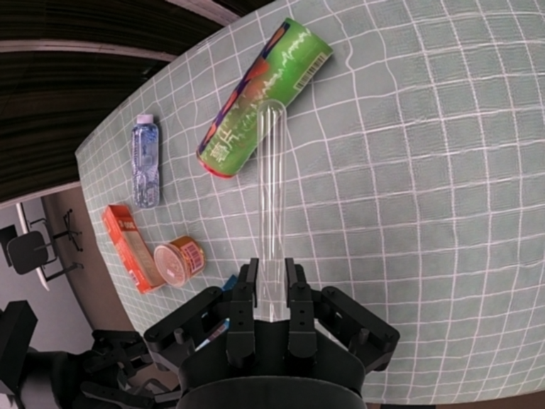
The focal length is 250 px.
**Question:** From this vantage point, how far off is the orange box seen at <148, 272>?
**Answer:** roughly 516 mm

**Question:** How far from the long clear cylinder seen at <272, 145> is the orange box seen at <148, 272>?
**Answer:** roughly 499 mm

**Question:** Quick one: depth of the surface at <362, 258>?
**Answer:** roughly 310 mm

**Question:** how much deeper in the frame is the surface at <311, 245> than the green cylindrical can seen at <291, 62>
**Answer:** roughly 112 mm

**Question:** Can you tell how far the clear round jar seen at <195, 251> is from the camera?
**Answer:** roughly 426 mm

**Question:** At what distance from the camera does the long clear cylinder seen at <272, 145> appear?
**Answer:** roughly 153 mm

